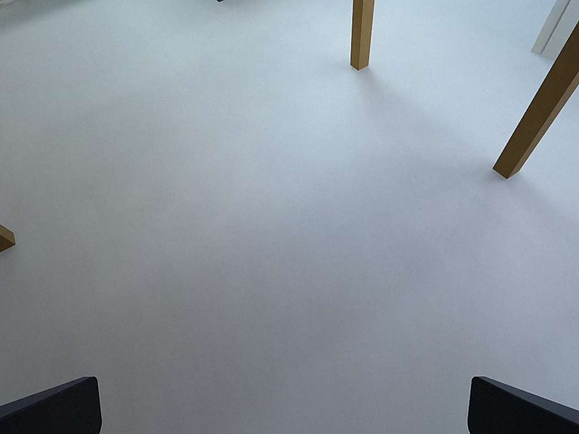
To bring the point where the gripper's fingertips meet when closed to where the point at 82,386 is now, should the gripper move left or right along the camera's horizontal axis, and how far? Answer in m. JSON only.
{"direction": "left", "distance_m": 0.045}

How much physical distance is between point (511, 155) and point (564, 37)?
28.10 inches

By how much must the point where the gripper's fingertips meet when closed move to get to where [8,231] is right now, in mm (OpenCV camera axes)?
(-1001, 7, 1146)

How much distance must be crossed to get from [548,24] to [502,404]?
6.086 feet

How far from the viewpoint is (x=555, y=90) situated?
88.7 cm

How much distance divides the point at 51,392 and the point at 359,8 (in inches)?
61.94

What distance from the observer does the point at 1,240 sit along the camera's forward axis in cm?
118.8

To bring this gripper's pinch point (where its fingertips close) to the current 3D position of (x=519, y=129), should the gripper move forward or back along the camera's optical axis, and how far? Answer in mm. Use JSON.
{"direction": "forward", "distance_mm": 945}

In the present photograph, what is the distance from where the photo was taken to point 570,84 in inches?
33.67

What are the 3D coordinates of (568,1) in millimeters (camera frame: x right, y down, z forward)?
(1077, -831, 1332)

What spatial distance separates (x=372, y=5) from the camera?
1355mm

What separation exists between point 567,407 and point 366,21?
1586 millimetres

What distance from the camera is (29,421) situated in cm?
6.1

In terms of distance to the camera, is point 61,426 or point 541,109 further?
point 541,109

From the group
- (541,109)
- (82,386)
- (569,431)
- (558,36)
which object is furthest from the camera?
(558,36)

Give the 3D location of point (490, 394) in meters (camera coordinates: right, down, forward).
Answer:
(0.043, 0.038, 0.075)

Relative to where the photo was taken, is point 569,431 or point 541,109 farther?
point 541,109

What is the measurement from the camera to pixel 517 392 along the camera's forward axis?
0.069m

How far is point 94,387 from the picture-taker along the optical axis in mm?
81

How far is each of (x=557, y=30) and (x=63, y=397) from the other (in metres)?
1.899

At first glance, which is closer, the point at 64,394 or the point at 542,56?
the point at 64,394

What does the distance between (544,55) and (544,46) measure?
0.043 m

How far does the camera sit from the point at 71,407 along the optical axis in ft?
0.238

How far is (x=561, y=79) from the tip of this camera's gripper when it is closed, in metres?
1.105

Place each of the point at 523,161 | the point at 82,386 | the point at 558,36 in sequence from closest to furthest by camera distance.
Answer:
the point at 82,386 < the point at 523,161 < the point at 558,36

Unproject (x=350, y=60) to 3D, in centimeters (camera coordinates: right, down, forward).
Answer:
(27.9, -71.2, 157.0)

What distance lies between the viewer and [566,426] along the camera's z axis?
2.16 inches
